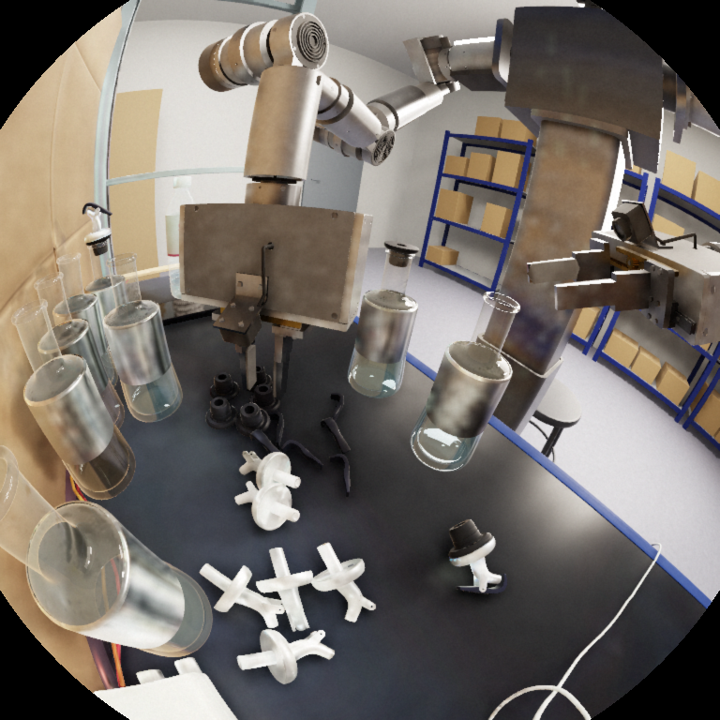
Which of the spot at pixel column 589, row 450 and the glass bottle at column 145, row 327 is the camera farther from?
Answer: I think the spot at pixel column 589, row 450.
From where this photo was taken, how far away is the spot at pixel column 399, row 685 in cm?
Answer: Close to 9.5 cm.
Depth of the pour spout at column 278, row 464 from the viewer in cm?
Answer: It's about 20.3 cm away.
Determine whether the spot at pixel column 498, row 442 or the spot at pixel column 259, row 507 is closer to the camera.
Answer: The spot at pixel column 259, row 507, by the look of it.
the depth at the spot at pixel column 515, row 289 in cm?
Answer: 45.2 cm from the camera.
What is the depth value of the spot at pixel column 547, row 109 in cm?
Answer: Somewhere near 27.6 cm.
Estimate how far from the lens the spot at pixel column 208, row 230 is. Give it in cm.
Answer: Roughly 18.8 cm from the viewpoint.
